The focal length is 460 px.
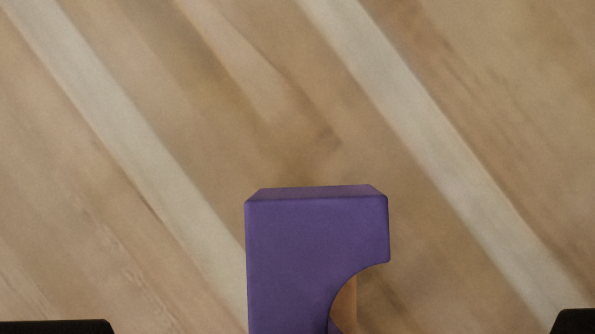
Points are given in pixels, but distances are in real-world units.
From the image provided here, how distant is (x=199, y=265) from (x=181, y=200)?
37 mm

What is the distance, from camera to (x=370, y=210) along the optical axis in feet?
0.414

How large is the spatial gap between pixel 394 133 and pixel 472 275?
8.8 centimetres

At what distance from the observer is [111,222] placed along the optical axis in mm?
257

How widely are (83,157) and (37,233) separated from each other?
0.164ft

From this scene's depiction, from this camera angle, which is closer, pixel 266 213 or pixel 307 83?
pixel 266 213

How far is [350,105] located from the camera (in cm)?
25.3

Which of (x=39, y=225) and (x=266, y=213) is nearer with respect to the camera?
(x=266, y=213)

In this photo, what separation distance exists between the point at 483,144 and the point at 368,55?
0.259 feet

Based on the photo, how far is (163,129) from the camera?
25.5 cm

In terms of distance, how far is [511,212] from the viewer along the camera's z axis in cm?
25.2

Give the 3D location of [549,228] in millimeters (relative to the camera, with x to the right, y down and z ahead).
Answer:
(136, 33, 251)

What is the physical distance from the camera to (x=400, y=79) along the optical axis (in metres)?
0.252

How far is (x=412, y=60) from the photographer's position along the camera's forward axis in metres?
0.251

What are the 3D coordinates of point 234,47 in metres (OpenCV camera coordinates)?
(-0.034, -0.065, 0.254)

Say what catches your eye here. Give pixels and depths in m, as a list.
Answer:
- purple block (279,221): 0.127 m

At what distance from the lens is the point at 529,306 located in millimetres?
252
